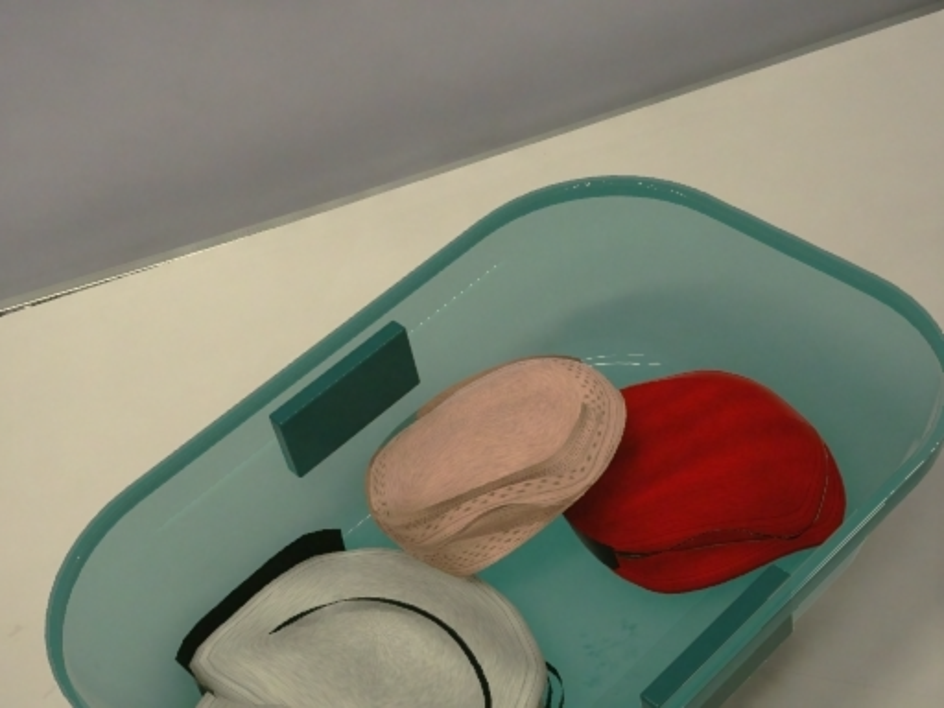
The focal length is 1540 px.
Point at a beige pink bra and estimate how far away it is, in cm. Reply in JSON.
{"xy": [436, 482], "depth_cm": 66.6}
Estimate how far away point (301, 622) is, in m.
0.646
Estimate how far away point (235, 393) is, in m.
0.806
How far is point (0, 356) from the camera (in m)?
0.857
